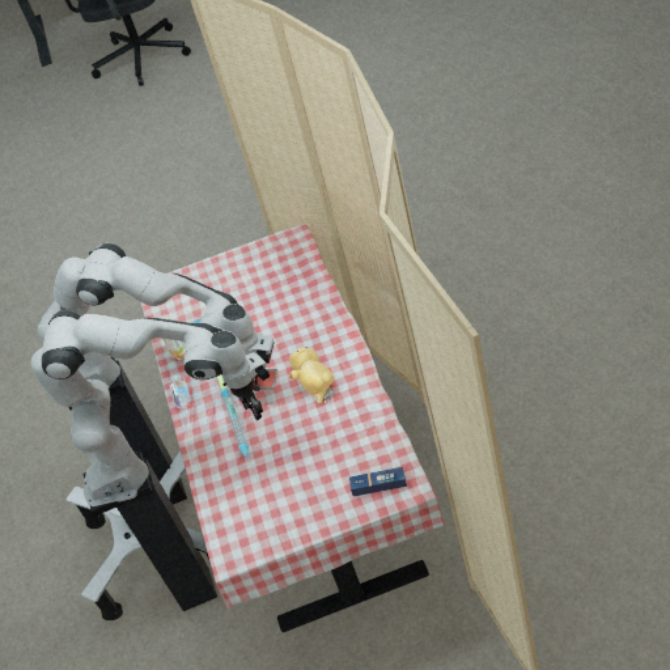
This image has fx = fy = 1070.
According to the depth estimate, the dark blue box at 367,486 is 3.3 m from the camera.
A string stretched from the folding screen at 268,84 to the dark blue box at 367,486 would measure 1.5 m.
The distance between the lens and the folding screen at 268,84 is 3.8 m.
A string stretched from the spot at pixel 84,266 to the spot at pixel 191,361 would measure 0.6 m.
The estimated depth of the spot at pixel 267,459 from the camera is 3.5 m.
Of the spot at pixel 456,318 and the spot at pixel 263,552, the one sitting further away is the spot at pixel 263,552.
